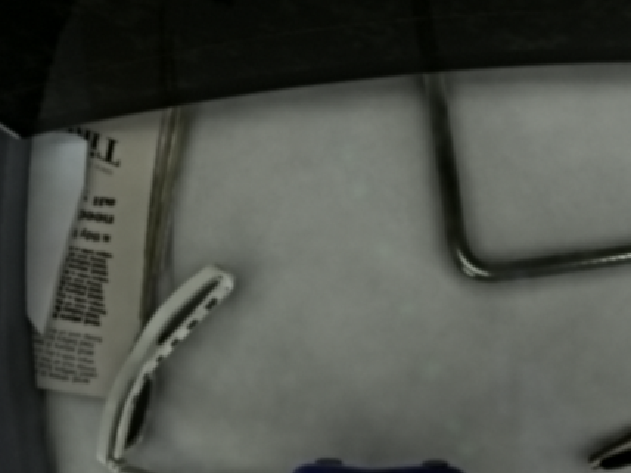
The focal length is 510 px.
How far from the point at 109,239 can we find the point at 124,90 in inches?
3.52

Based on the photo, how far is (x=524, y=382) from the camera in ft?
0.76

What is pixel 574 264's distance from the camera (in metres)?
0.23

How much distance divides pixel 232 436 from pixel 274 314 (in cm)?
6.9

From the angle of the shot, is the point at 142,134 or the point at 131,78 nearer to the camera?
the point at 131,78

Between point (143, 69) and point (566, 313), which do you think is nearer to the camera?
point (143, 69)

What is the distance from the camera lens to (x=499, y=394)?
233mm

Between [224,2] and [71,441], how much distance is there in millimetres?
251

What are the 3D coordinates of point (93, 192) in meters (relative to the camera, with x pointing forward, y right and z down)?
(0.287, -0.134, -0.025)

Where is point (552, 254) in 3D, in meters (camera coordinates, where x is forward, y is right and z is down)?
(0.242, 0.121, 0.010)

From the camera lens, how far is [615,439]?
0.22 meters

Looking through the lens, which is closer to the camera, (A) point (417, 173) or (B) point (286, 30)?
(B) point (286, 30)

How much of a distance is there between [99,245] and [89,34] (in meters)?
0.13

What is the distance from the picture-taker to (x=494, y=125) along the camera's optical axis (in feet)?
0.86

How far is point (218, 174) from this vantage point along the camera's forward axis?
28.1 cm

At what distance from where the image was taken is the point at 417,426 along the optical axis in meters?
0.24

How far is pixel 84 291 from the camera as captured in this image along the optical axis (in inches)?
10.82
